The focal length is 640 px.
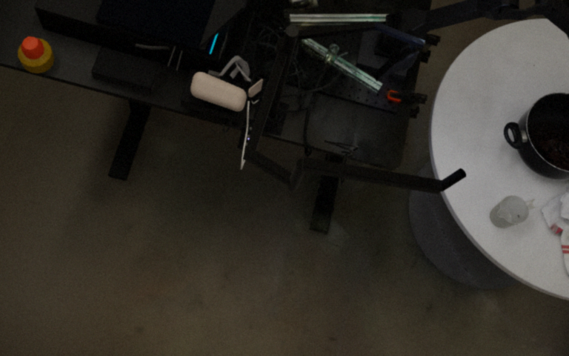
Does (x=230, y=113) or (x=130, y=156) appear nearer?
(x=230, y=113)

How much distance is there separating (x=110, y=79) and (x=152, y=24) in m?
0.185

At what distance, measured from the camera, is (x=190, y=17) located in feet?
5.355

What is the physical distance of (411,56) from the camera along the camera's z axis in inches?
52.18

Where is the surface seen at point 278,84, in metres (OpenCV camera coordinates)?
(-0.013, -0.218, 1.493)

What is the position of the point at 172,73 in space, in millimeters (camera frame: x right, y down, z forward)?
(-301, -281, 1721)

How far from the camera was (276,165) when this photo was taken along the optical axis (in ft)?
4.095

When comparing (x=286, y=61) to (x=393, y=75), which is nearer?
(x=286, y=61)

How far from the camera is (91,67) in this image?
5.567ft

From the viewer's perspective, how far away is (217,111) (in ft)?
5.466

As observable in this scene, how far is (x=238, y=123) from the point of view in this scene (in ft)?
5.570

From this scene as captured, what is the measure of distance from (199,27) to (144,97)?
9.32 inches

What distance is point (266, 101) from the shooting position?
1.316 meters

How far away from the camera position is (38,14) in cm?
164.2

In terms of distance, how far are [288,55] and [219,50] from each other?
337 millimetres

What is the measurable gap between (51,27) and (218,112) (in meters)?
0.495

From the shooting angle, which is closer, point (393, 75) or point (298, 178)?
point (298, 178)
